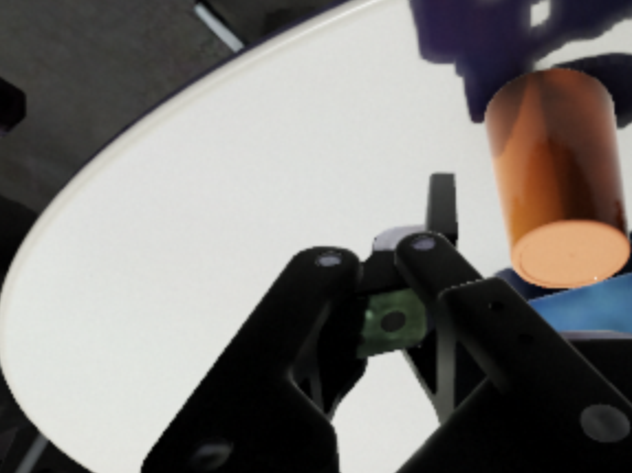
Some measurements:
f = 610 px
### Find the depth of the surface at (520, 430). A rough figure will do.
approximately 3 in

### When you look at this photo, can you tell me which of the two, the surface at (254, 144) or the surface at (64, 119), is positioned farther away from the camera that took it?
the surface at (64, 119)

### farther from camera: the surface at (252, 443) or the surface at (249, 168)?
the surface at (249, 168)

